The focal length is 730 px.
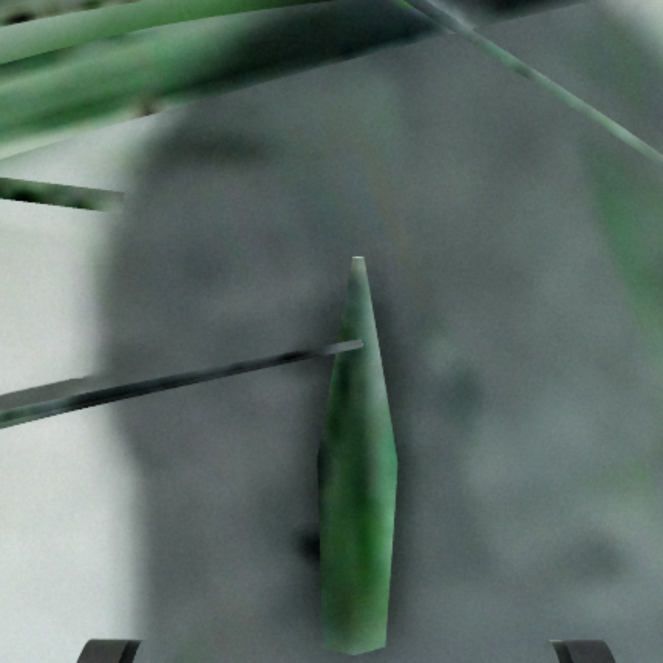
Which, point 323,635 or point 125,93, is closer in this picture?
point 125,93

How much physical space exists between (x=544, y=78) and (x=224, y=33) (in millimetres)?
56

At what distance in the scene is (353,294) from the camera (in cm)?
13.0

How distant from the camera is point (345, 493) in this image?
14.4 cm

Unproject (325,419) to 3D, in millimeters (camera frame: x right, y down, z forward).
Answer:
(-1, 14, 141)

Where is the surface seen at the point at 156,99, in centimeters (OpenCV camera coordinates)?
(-3.0, -4.1, 12.1)

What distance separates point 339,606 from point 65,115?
0.342 ft

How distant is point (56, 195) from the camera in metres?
0.129

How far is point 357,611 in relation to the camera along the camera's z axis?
6.04 inches

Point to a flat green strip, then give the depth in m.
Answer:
(368, 541), 0.148 m

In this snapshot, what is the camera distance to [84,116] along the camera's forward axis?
0.123 m

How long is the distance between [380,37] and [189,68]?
0.034m

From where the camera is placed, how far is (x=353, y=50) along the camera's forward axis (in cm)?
11.7

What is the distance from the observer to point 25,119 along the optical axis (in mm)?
123

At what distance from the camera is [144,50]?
11.8cm

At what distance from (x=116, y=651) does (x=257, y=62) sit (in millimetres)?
86
